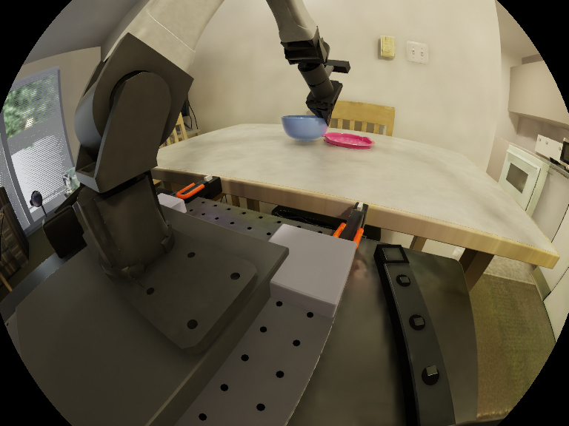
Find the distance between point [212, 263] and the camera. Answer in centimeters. 12.8cm
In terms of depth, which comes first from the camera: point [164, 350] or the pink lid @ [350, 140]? Point [164, 350]
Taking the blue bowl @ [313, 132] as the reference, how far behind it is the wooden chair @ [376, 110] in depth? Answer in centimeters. 31.1cm
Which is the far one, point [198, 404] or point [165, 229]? Point [165, 229]
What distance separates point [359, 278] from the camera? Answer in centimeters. 19.7cm
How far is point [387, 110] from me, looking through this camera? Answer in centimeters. 82.2cm
